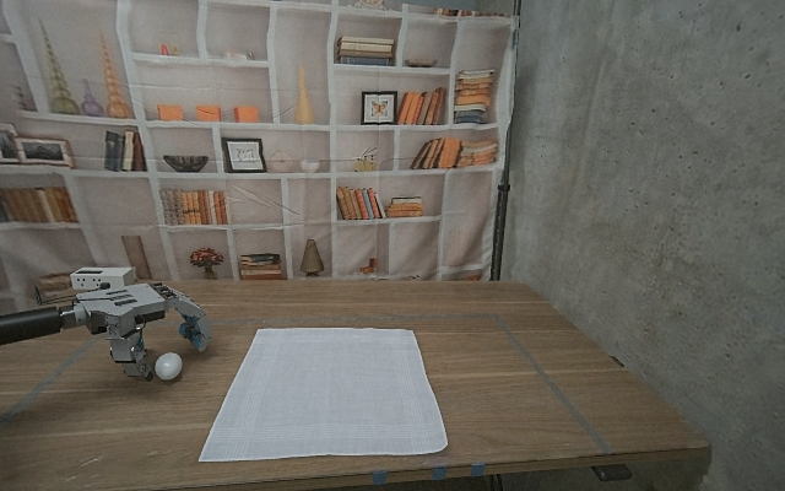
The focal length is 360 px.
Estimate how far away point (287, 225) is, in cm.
115.2
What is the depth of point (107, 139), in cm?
97.9
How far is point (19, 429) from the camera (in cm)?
60.2
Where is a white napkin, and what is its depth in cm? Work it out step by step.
Location: (318, 406)
Edge pixels: (225, 395), (431, 388)
Span in the image = √((431 − 225)² + (395 − 388)²) = 206 px
Real span ≈ 40.8 cm
Depth = focal length × real span ÷ span in the image = 360 × 40.8 ÷ 206 = 71.3 cm
